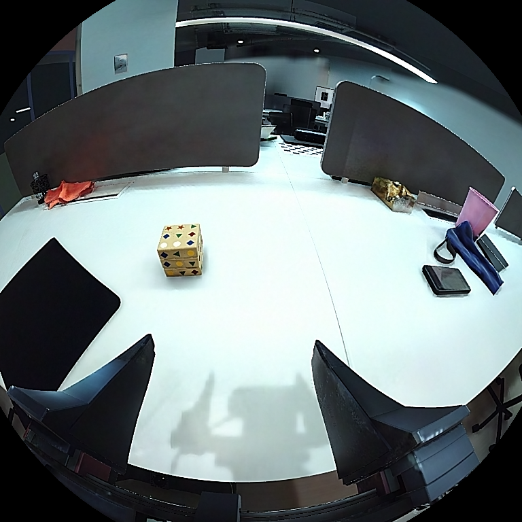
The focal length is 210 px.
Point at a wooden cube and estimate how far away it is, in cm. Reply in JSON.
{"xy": [181, 255], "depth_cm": 26.8}
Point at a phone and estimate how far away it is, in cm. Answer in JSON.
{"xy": [448, 286], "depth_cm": 30.7}
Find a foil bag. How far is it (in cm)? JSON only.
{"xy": [399, 197], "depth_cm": 51.3}
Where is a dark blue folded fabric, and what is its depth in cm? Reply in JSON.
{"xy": [486, 272], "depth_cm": 35.0}
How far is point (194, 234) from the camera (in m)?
0.280
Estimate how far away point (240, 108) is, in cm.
45.0
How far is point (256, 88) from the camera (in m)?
0.408
